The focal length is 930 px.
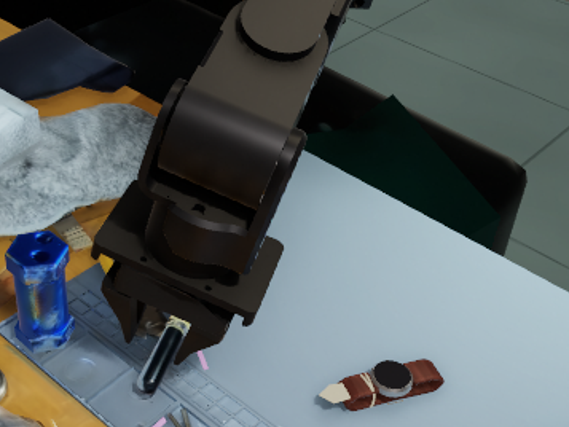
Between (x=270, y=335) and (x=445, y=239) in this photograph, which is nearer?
(x=270, y=335)

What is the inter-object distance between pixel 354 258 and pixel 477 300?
96 mm

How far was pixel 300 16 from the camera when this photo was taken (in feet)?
1.64

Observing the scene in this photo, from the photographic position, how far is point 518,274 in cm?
72.9

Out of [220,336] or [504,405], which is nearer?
[220,336]

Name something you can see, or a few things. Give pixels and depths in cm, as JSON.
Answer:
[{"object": "black handled brush", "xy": [163, 354], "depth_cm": 61.2}, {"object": "blue hexagonal column", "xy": [50, 325], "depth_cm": 61.0}]

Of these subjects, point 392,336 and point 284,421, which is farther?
point 392,336

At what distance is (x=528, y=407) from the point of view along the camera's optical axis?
62.6 centimetres

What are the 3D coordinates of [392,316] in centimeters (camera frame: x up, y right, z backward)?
(-7.5, 7.8, -68.1)

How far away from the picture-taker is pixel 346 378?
2.006ft

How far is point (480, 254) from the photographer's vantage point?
2.443 ft

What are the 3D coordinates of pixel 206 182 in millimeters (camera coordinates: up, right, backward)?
(16, -40, -478)

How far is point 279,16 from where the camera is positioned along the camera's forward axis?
49.6 cm

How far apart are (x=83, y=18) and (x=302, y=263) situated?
5.975 ft

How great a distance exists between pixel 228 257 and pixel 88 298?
203 millimetres

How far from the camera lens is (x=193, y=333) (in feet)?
1.77

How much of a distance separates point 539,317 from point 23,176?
0.42m

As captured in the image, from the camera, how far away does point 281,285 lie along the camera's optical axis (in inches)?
27.34
